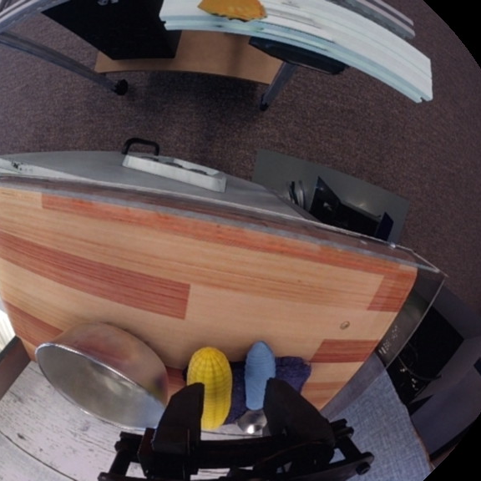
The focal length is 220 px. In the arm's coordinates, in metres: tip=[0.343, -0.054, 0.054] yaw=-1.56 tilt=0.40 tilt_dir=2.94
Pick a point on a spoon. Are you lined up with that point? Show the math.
Spoon: pixel (254, 372)
Going straight down, the gripper lands at: (231, 337)
Error right in the picture ≈ 0.017 m
Error up in the picture ≈ -0.020 m
Picture right, in the arm's axes = (cos(yaw), sin(yaw)) = (cos(-1.56), sin(-1.56)) = (0.011, -1.000)
Picture up, in the arm's axes = (-sin(yaw), cos(yaw)) = (1.000, 0.011)
Move = error right · picture right + error up · picture up = 0.017 · (0.011, -1.000) + (-0.020) · (1.000, 0.011) = (-0.020, -0.017) m
New position = tip + move = (0.343, -0.054) + (-0.020, -0.017) = (0.323, -0.071) m
Length of the move = √((-0.020)² + (-0.017)²) = 0.026 m
Lined up (within 0.02 m)? 0.026 ≥ 0.02, so no
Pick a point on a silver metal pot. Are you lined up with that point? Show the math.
Silver metal pot: pixel (124, 371)
Going straight down, the gripper lands at: (231, 337)
Error right in the picture ≈ -0.065 m
Error up in the picture ≈ 0.002 m
Picture right, in the arm's axes = (cos(yaw), sin(yaw)) = (cos(-1.56), sin(-1.56)) = (0.011, -1.000)
Picture up, in the arm's axes = (-sin(yaw), cos(yaw)) = (1.000, 0.011)
Move = error right · picture right + error up · picture up = -0.065 · (0.011, -1.000) + 0.002 · (1.000, 0.011) = (0.001, 0.065) m
New position = tip + move = (0.343, -0.054) + (0.001, 0.065) = (0.344, 0.011) m
Length of the move = √(0.001² + 0.065²) = 0.065 m
Lined up (within 0.02 m)? 0.065 ≥ 0.02, so no
